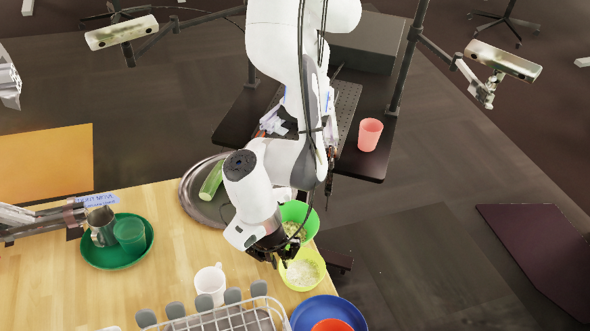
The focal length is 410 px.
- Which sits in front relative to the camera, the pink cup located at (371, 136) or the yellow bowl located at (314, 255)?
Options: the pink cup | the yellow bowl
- the yellow bowl
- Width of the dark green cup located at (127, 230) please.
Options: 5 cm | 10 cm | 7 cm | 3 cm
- 7 cm
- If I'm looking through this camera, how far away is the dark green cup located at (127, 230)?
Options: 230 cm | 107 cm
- 107 cm
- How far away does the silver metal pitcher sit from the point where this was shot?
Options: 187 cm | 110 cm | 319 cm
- 110 cm
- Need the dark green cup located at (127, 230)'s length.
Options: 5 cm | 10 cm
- 10 cm
